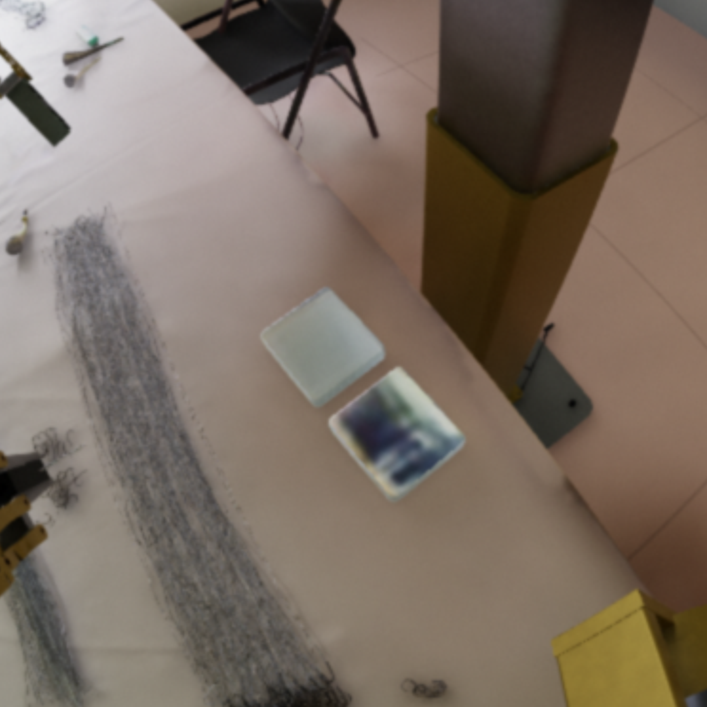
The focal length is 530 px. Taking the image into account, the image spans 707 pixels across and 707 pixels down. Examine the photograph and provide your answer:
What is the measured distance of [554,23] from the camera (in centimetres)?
30.8

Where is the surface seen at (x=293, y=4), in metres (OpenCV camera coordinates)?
(-0.141, -0.850, 1.105)

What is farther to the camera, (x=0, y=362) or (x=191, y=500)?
(x=0, y=362)

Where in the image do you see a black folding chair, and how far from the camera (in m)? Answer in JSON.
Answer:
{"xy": [259, 56], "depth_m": 1.367}

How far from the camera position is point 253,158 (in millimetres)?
520

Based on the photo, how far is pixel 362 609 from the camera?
0.332 metres

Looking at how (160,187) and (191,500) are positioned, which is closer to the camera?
(191,500)

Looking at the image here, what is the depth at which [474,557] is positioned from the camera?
0.340 m

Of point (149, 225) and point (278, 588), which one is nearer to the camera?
point (278, 588)

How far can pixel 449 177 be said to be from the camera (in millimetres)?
552

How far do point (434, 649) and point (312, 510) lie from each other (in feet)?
0.423

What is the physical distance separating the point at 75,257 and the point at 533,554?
0.488 m

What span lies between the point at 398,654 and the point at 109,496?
0.244 meters

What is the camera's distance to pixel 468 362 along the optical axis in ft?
1.324

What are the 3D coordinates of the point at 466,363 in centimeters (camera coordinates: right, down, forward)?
(8.6, 0.8, 40.3)

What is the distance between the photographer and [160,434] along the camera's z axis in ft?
1.296

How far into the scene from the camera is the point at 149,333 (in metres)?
0.438

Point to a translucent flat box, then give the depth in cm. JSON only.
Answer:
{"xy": [327, 348], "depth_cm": 40.2}

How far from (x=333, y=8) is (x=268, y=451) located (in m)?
1.022
